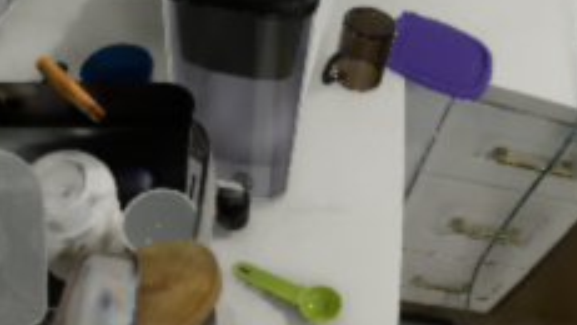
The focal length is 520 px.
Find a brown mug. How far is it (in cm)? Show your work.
Pixel: (360, 71)
Opposite edges: (347, 89), (373, 7)
Span in the image = √((373 − 347)² + (89 − 7)²) = 86 px
True span ≈ 11.4 cm
Depth = focal length × true span ÷ span in the image = 520 × 11.4 ÷ 86 = 68.9 cm
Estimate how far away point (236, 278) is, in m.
0.507
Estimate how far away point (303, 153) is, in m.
0.606
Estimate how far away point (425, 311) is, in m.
1.548
